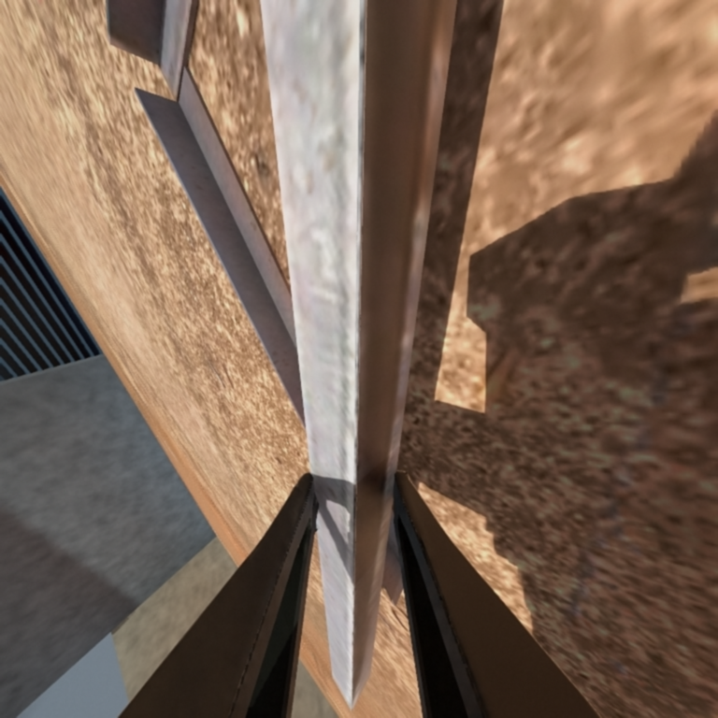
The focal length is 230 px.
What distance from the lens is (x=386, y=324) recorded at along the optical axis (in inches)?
2.09

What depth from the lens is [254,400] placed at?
27.5 centimetres

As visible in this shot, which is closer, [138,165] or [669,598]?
[669,598]

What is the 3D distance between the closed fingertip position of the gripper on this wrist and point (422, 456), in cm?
6.2

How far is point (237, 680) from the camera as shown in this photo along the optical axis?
0.115 ft

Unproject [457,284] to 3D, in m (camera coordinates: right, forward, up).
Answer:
(0.039, 0.089, 0.029)

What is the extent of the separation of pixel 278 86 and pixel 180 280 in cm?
30.1

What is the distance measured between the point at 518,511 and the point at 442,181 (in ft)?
0.495

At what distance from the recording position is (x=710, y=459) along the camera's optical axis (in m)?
0.066

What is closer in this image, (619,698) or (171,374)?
(619,698)

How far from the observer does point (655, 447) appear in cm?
7.3

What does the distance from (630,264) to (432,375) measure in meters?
0.071

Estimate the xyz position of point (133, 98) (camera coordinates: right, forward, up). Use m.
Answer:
(-0.176, 0.176, 0.203)

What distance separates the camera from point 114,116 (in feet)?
0.675

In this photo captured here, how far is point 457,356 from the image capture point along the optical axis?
10.0 centimetres

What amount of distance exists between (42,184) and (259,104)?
3.214 feet

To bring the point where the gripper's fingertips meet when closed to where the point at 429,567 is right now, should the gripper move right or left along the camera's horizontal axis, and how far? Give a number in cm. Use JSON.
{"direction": "right", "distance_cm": 1.8}

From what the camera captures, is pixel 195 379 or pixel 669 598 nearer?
pixel 669 598

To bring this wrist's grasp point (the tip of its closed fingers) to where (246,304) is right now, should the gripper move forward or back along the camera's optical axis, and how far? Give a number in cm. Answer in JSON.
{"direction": "forward", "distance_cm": 5.7}

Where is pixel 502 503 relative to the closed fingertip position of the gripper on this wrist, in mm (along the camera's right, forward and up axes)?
(76, 24, -24)

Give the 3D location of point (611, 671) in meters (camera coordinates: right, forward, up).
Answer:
(0.130, 0.117, -0.161)

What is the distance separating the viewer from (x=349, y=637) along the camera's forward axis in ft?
0.399

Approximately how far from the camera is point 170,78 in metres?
0.137

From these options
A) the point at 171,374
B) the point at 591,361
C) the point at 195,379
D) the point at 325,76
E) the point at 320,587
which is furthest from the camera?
the point at 171,374

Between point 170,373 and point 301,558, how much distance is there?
645 millimetres

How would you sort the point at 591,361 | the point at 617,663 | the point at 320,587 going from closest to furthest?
the point at 591,361
the point at 617,663
the point at 320,587
